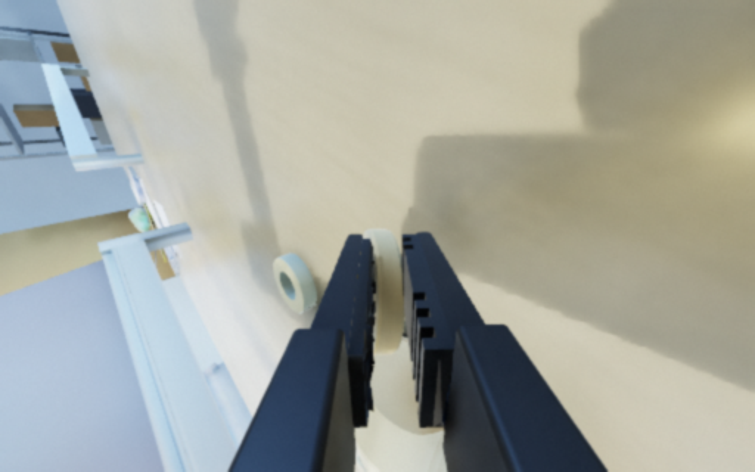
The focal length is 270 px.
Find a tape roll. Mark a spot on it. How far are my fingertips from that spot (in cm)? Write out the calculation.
Where the fingertips would meet: pixel (389, 262), depth ≈ 7.1 cm
Tape roll: pixel (297, 276), depth ≈ 19.5 cm
Forward = object depth - fingertip depth = 19.5 - 7.1 = 12.4 cm
Right of the fingertips ≈ -6.1 cm
Down from the fingertips ≈ 2.2 cm
Straight-line distance = √(forward² + right² + down²) = √(12.4² + (-6.1)² + 2.2²) = 14.0 cm
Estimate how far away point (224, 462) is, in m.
0.282
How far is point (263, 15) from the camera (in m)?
0.146
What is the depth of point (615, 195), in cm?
6.6
